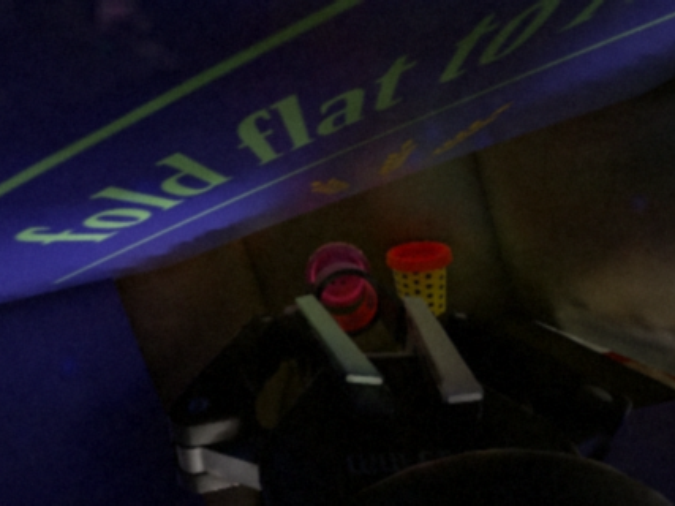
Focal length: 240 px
The point at <546, 233> — depth in inches? Number only. Answer: 7.6
Is the point at <237, 166> more distant from the camera than 0.6 inches? (Y/N) Answer: Y
Which is more close to camera, the point at <625, 307> or the point at <644, 426>? Answer: point at <644, 426>
